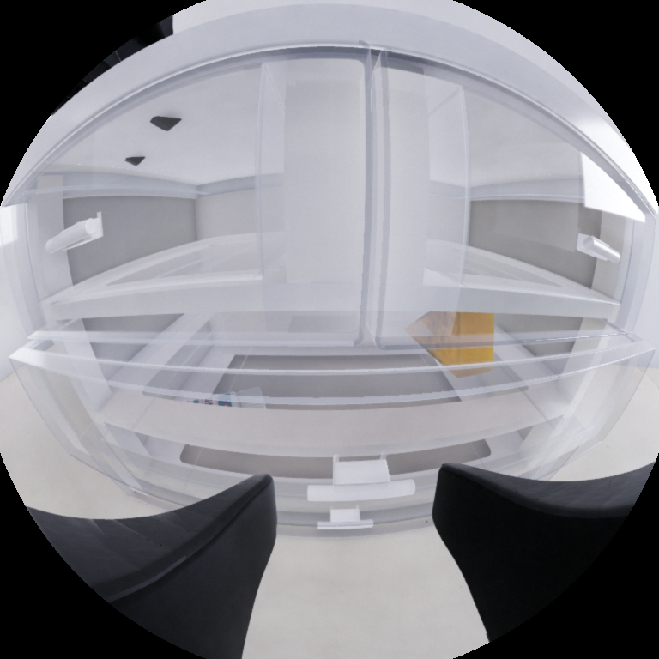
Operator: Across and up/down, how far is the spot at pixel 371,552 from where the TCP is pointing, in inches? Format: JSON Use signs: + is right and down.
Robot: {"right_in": 0.7, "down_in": 3.2}
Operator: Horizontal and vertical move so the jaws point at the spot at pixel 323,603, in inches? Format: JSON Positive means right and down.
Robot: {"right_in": -0.5, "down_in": 4.0}
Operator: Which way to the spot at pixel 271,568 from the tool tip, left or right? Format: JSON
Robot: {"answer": "left"}
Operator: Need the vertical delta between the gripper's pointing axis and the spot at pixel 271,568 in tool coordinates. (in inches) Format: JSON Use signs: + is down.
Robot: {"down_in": 3.5}
